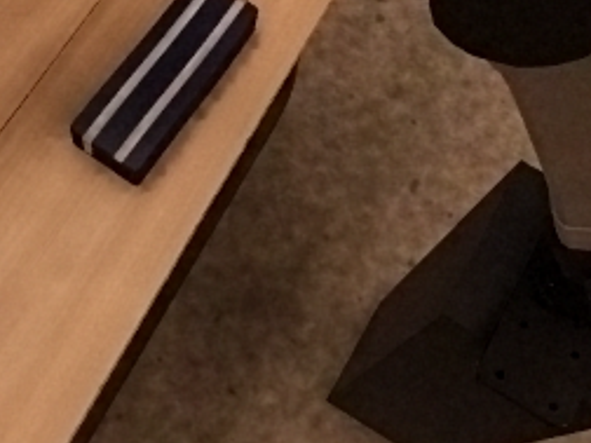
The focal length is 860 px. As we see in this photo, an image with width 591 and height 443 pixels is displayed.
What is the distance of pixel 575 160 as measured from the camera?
41.4 centimetres

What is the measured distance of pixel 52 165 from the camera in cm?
59.8

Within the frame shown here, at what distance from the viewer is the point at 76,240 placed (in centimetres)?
58.3

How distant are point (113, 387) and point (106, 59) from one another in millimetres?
466

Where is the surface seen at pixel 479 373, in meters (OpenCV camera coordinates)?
(0.123, 0.100, 0.585)

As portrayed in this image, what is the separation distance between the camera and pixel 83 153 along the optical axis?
1.981 feet

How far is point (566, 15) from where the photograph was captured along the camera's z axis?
28.4cm

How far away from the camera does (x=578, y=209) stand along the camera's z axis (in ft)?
1.498

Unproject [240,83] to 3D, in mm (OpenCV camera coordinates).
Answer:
(-41, -105, 640)

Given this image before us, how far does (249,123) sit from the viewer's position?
2.069 feet

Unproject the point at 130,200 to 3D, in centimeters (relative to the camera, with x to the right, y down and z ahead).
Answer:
(-11.5, -1.6, 59.8)

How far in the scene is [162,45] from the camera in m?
0.606

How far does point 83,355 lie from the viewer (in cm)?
56.0
